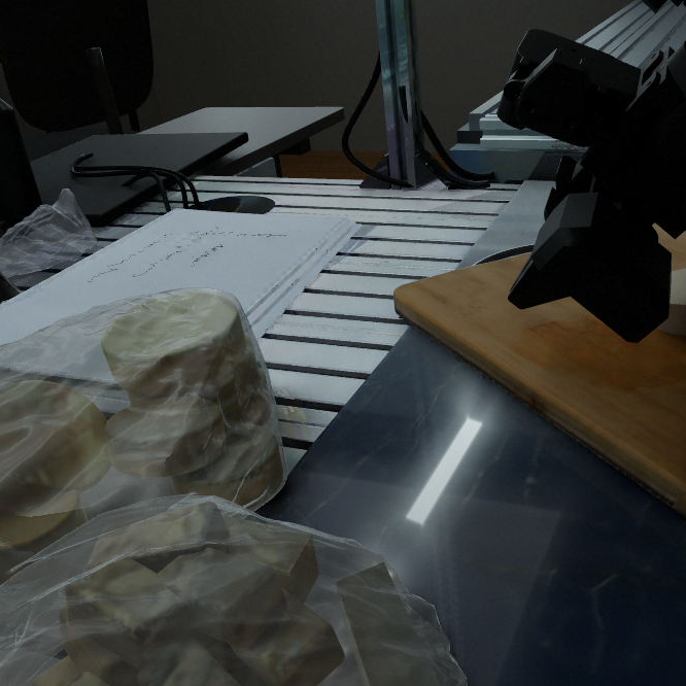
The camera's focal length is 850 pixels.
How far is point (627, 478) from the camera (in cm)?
40.7
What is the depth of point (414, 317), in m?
0.57
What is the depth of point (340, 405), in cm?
49.5
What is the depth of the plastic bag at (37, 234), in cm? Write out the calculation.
Actual span: about 4.8 cm
Endpoints: (25, 217), (57, 263)
Span in pixels = sqrt((57 - 25)^2 + (263 - 217)^2) = 56 px
Distance = focal length * actual span / span in pixels = 850 * 4.8 / 56 = 72.9 cm
